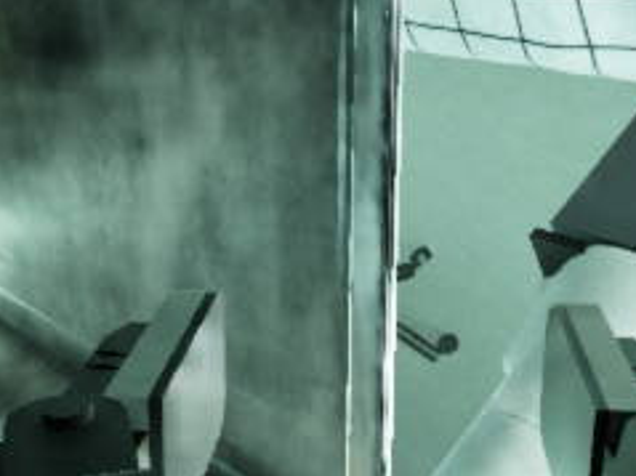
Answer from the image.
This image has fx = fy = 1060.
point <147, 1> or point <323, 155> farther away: Point <147, 1>
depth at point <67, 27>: 275 millimetres
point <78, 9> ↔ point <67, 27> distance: 8 millimetres
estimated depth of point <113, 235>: 278 millimetres
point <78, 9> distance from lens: 269 millimetres
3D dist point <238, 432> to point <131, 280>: 51 millimetres
